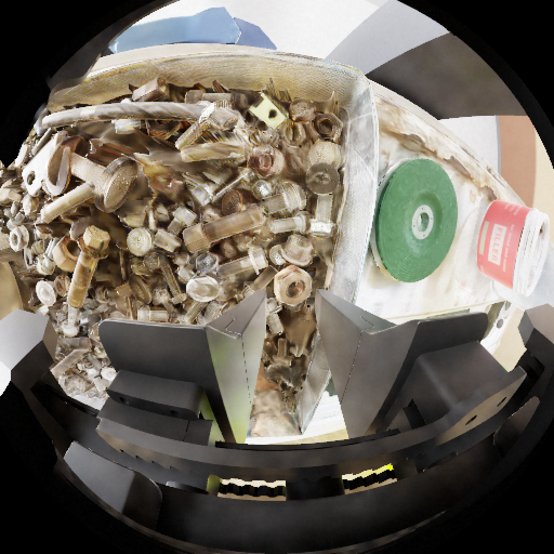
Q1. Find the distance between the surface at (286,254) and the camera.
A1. 0.11 metres

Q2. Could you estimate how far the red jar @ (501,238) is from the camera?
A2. 0.14 metres

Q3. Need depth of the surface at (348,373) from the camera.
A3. 0.07 metres

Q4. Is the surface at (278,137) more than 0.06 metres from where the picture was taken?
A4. yes

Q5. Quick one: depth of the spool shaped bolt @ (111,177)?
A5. 0.06 metres

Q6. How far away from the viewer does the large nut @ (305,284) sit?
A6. 0.12 metres

